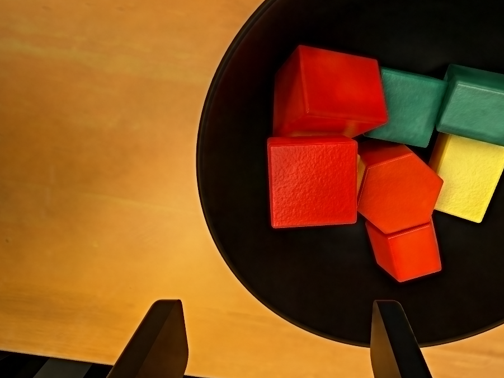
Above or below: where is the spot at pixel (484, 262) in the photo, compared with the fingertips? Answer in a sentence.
In the photo, the spot at pixel (484, 262) is above the fingertips.
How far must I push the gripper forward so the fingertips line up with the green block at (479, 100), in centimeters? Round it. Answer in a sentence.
The approach depth from the fingertips to the green block at (479, 100) is about 7 cm.
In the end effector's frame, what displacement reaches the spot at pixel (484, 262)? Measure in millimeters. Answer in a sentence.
It's 105 mm to the right, 33 mm down and 81 mm forward.
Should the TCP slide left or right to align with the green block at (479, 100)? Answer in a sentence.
Aligning the TCP with the green block at (479, 100) requires a shift to the right.
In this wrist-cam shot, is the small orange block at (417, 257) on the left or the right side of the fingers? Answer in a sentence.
For alignment with the small orange block at (417, 257), the direction of travel is right.
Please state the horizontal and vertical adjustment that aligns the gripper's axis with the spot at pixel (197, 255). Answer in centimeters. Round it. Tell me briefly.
You'd move 6 cm to the left and 5 cm down.
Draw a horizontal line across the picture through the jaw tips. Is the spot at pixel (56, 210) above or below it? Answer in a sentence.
In the picture, the spot at pixel (56, 210) is above the jaw tips.
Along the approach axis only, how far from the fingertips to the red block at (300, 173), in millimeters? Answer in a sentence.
The approach depth from the fingertips to the red block at (300, 173) is about 54 mm.
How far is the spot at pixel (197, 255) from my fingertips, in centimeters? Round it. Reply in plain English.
Straight-line range from the fingertips to the spot at pixel (197, 255): 15 cm.
